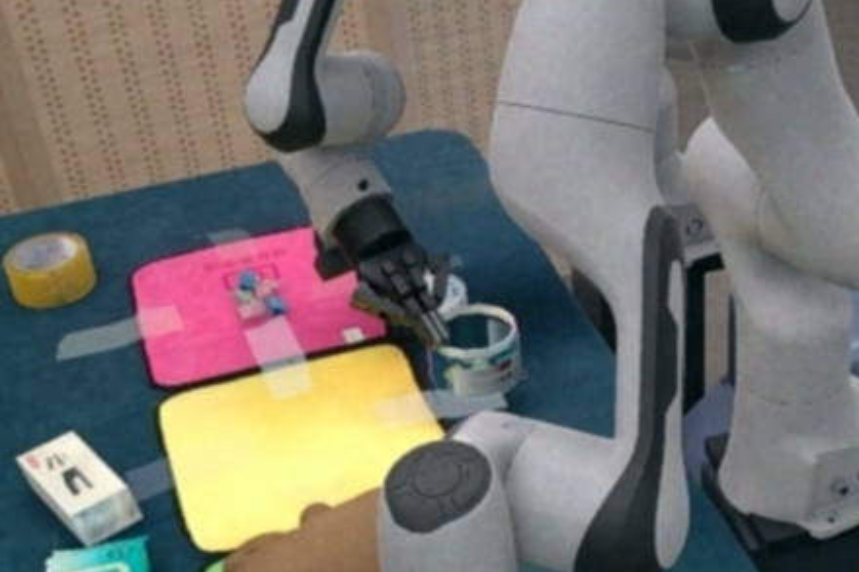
Query: the small white box broader than 0.092 m
Reply YES or NO.
Result: NO
Query: How wide must the gripper open to fit around the yellow tape roll?
Result: 0.10 m
Query: What depth would a depth sensor at the camera report for the small white box?
Result: 1.51 m
